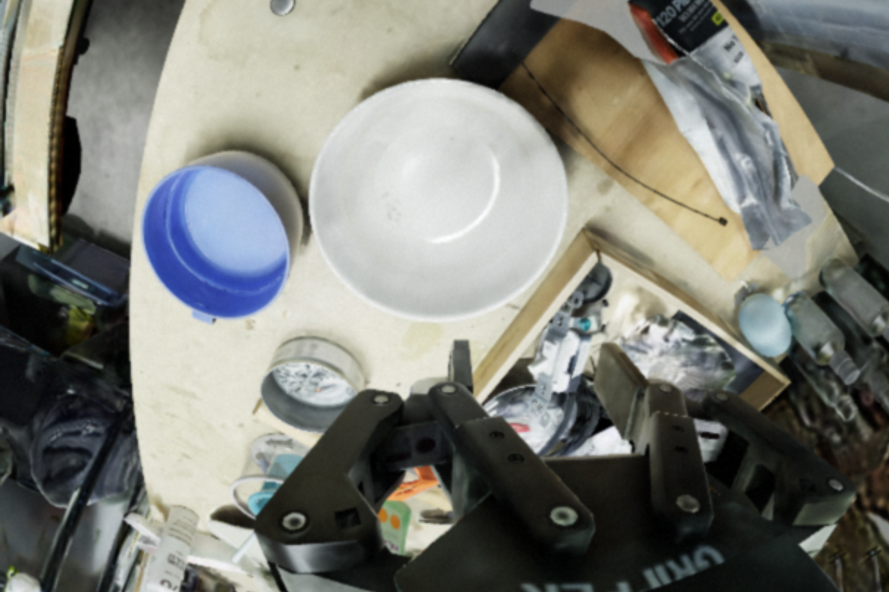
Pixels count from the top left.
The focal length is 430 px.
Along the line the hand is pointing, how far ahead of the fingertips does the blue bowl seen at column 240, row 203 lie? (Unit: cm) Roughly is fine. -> 12 centimetres
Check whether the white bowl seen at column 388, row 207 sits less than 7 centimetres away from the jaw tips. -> No
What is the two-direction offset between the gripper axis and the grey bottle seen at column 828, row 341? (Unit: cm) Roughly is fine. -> Right: 29 centimetres, down: 4 centimetres
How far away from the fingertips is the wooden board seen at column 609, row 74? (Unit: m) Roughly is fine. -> 0.17 metres
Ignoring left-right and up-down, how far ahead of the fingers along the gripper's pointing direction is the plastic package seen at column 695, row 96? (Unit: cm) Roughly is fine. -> 7 centimetres
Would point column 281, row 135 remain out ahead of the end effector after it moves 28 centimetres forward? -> No
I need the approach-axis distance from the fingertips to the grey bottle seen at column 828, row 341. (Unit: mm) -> 94 millimetres
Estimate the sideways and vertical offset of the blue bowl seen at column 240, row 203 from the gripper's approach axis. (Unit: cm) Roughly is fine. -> Left: 18 centimetres, up: 6 centimetres
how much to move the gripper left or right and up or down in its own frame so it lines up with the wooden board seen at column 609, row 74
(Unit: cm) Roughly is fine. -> Right: 6 centimetres, up: 13 centimetres
